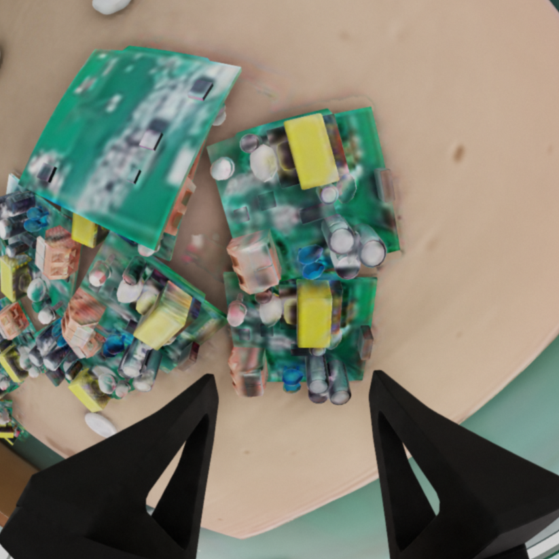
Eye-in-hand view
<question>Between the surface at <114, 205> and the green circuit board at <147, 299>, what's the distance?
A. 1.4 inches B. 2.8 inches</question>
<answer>A. 1.4 inches</answer>
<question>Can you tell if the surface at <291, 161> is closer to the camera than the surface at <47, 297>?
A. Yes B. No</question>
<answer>A. Yes</answer>
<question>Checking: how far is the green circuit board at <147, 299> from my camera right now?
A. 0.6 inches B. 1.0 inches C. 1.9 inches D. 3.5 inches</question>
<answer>D. 3.5 inches</answer>
